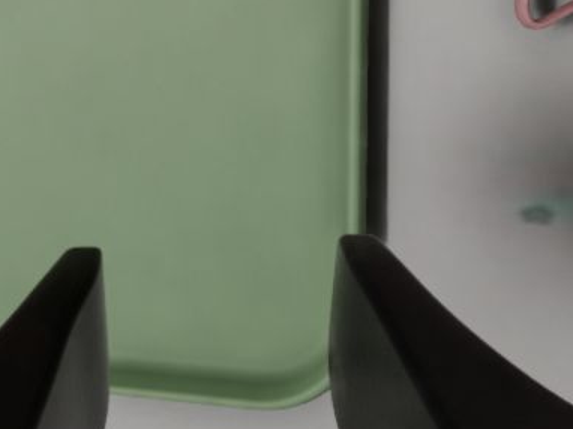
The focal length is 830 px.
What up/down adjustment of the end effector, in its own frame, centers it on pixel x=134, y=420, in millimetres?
Down by 142 mm.
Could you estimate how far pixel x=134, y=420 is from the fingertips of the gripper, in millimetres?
~189 mm.
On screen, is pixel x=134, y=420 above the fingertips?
No.
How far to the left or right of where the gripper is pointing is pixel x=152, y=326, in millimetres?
Left by 19 mm.
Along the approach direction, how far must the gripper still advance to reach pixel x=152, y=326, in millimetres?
~126 mm.
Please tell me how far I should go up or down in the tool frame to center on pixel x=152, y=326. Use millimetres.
Down by 103 mm.
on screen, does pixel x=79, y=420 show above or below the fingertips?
Below.
